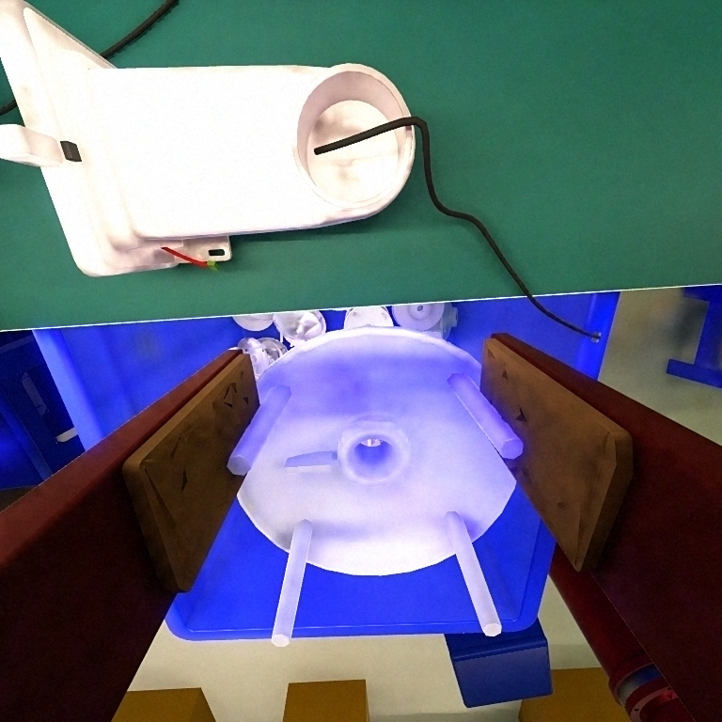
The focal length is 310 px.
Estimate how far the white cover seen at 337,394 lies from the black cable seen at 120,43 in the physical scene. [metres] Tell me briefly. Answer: The distance is about 0.207 meters.
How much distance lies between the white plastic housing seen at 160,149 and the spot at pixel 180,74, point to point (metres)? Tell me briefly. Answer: Close to 0.027 meters.
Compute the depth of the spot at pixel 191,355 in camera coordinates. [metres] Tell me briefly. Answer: I'd estimate 0.450 meters.
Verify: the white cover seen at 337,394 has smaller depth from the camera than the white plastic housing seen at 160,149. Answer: yes
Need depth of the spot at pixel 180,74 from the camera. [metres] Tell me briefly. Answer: Maybe 0.117 meters.
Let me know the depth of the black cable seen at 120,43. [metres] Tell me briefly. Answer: About 0.151 meters from the camera.
